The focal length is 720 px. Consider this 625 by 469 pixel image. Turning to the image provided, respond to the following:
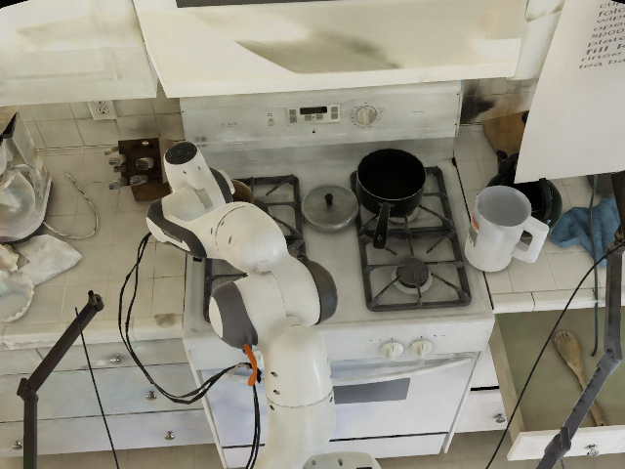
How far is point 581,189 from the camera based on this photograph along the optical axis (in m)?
2.01

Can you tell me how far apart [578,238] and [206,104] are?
103.2 cm

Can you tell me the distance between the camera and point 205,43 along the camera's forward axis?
1364 mm

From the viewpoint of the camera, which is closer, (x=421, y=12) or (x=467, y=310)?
(x=421, y=12)

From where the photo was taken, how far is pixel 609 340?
1175 mm

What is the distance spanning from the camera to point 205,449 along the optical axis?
2.52m

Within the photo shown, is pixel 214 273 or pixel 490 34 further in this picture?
pixel 214 273

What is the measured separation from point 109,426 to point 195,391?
1.07 m

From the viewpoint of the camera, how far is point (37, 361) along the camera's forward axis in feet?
6.12

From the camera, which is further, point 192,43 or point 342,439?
point 342,439

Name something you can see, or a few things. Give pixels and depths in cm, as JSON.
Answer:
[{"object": "plastic pitcher", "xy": [487, 242], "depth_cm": 175.3}, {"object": "burner grate", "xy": [373, 307], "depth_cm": 179.0}, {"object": "wooden spoon", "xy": [567, 351], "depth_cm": 190.4}, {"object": "black pot", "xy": [378, 184], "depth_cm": 200.2}]

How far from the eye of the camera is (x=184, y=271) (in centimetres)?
186.4

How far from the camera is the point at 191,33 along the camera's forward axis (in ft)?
4.49

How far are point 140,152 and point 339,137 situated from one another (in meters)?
0.53

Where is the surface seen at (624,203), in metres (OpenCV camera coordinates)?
(0.517, -0.051, 1.201)

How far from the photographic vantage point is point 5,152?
1.78m

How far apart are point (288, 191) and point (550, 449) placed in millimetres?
1131

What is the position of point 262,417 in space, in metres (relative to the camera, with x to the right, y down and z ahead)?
(-0.145, 0.529, 2.093)
